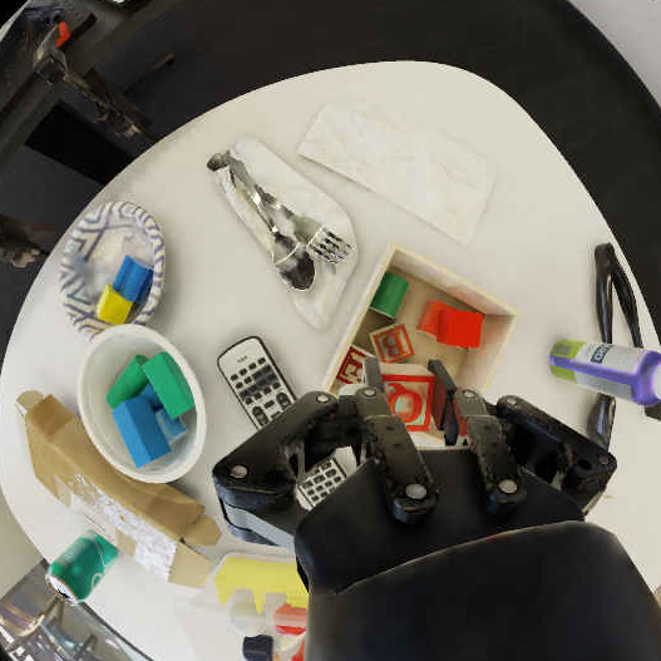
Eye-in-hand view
**Find the real distance, not the image one, between the spot at pixel 351,205 and the green soda can near 65,570. I need it in m. Roughly is fine. Number only.**
0.56

**Quick check: how far is the cream paper towel near 464,182 from the letter block near 394,335 (m)? Roughly is fine. Number only.**
0.19

**Any idea how far the spray bottle near 622,371 is from the blue block near 147,442 (m)? Roughly is fine. Number only.**
0.42

**In this picture, how far from the camera is the blue block near 147,442 (m)? Roughly is fine. Number only.**
0.25

